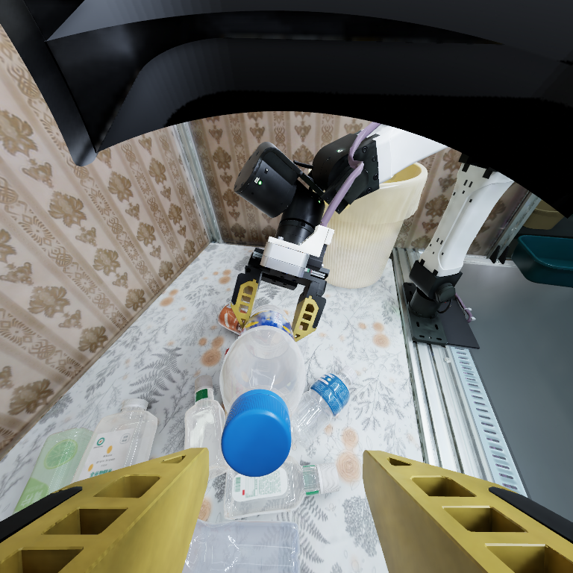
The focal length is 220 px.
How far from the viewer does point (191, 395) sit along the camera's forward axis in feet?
1.46

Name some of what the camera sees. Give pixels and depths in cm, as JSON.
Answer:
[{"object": "clear plastic bottle", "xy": [265, 344], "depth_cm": 14.0}, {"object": "teal basket", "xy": [543, 257], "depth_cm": 69.0}]

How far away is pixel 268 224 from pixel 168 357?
0.58 m

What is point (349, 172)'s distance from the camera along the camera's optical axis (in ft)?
0.80

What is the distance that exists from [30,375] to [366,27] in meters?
0.69

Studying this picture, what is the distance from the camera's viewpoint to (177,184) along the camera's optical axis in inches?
29.08

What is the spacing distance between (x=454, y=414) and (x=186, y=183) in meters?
0.97

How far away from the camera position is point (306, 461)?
35.4cm

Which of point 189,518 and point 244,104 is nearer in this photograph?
point 244,104

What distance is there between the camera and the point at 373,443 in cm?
36.7

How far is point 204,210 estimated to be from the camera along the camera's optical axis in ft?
2.81

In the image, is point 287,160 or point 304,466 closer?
point 287,160

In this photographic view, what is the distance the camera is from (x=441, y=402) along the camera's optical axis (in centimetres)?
41.8

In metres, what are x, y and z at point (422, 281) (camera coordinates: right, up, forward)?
(0.294, 0.010, 0.470)

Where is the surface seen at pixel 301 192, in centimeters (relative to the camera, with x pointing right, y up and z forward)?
(2.0, 12.8, 29.5)

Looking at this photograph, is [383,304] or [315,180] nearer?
[315,180]

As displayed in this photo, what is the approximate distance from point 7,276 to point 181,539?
22.76 inches

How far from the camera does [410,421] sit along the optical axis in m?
0.39
